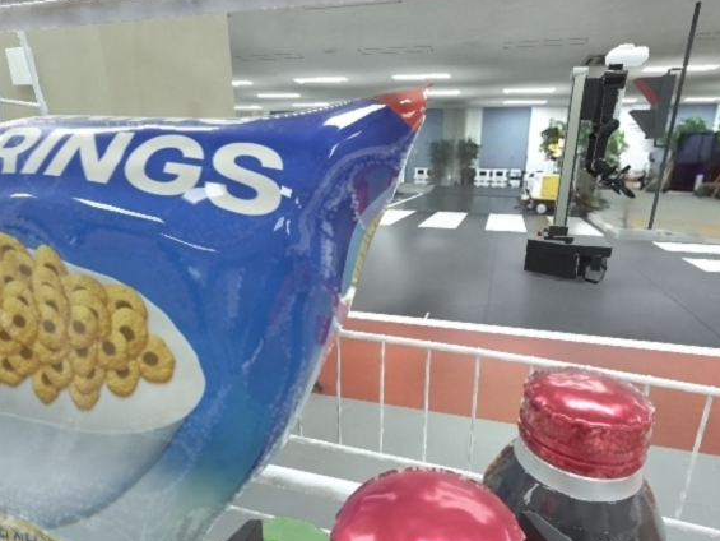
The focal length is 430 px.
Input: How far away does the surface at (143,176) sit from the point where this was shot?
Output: about 161 mm
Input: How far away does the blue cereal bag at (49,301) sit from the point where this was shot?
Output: about 182 mm
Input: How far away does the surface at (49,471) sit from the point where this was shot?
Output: about 183 mm
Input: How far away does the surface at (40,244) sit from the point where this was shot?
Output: about 171 mm
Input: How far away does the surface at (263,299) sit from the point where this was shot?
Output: about 149 mm
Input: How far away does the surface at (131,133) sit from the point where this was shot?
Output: about 173 mm
